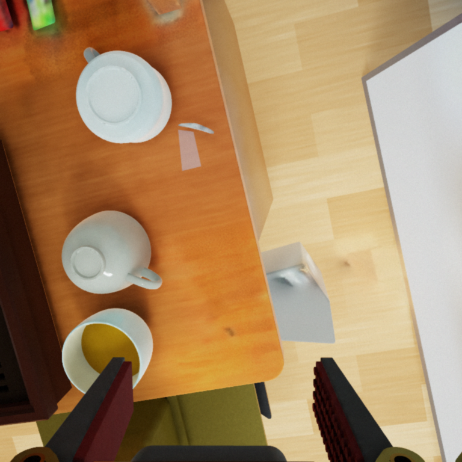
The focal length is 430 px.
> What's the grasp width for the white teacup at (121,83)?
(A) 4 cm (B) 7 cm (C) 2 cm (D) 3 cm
B
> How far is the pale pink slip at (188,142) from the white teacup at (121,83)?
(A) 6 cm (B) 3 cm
A
